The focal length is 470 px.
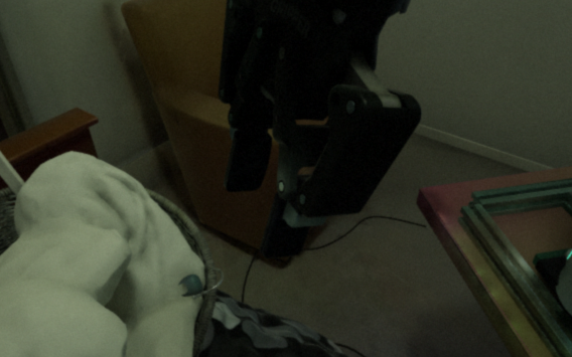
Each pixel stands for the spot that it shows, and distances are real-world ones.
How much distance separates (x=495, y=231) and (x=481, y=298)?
11.7cm

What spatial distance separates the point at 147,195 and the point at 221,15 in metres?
1.365

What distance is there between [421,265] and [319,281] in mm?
405

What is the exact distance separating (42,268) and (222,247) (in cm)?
155.5

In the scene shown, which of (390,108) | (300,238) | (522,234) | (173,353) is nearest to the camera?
(390,108)

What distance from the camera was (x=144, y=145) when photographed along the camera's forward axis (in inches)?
82.49

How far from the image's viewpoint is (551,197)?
2.860ft

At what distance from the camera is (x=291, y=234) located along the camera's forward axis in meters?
0.229

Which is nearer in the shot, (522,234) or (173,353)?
(173,353)

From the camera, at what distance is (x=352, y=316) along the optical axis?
1.625 metres

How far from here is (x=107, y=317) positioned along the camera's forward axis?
0.313 m

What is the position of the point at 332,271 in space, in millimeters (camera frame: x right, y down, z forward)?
(179, 354, 1789)

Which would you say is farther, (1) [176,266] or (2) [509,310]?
(2) [509,310]

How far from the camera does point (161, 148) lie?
2.172 m

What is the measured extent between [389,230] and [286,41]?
1843 millimetres

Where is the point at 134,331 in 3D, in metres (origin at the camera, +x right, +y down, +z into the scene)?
(-0.128, 0.130, 0.400)

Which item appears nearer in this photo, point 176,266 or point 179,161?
point 176,266

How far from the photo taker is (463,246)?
2.679ft

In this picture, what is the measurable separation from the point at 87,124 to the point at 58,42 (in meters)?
0.924

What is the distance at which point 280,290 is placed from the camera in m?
1.718

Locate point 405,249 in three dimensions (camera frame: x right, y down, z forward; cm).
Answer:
(47.9, 28.7, 187.5)

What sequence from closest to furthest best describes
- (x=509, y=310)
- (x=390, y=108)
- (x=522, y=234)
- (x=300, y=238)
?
(x=390, y=108) < (x=300, y=238) < (x=509, y=310) < (x=522, y=234)

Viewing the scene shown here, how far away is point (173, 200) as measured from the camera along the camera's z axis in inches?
83.52
